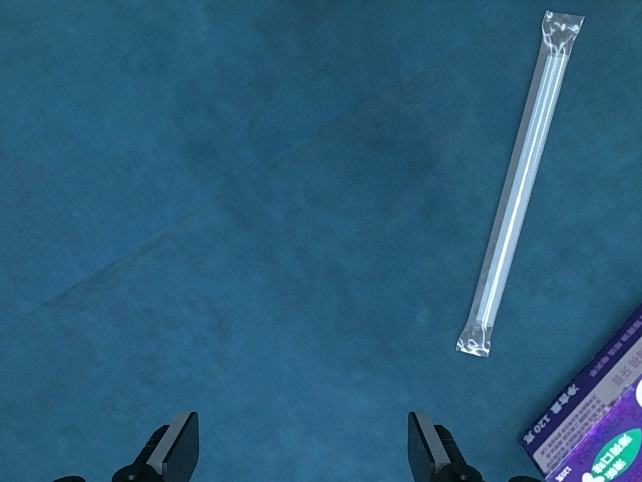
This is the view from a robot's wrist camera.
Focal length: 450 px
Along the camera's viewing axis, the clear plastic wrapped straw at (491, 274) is 0.308 m out.
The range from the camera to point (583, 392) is 0.321 m.
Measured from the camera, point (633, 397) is 0.294 m away.
